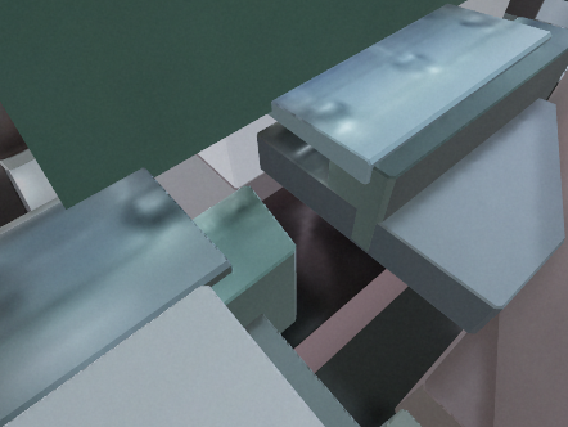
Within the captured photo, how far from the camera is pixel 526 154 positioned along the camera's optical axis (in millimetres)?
201

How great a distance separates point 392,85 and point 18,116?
6.40 inches

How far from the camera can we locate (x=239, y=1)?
0.143 m

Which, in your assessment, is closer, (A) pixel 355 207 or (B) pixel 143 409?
(B) pixel 143 409

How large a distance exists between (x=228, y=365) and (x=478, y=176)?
0.523ft

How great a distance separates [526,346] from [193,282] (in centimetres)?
15.5

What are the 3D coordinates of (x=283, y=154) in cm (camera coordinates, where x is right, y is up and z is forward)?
(-0.2, 3.3, 20.8)

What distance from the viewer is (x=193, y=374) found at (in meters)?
0.099

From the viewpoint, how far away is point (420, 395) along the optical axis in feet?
0.712

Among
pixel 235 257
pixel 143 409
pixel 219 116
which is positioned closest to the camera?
pixel 143 409

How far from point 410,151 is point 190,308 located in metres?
0.114

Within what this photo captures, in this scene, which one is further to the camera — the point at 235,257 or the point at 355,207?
the point at 355,207

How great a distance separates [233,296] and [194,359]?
0.084 ft

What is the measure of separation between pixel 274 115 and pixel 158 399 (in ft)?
0.469

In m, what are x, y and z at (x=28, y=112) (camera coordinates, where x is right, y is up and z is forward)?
(-0.084, 0.033, 0.113)

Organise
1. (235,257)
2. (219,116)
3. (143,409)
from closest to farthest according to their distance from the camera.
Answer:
(143,409), (235,257), (219,116)

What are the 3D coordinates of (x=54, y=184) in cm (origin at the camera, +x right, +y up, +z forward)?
(-8.8, 1.1, 13.1)

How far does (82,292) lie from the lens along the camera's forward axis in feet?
0.380

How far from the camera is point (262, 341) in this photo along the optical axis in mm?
138

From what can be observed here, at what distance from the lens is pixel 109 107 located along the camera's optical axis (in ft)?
0.426

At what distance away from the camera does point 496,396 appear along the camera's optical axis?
181 millimetres

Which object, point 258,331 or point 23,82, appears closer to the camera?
point 23,82

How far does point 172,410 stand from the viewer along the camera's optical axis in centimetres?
9.3
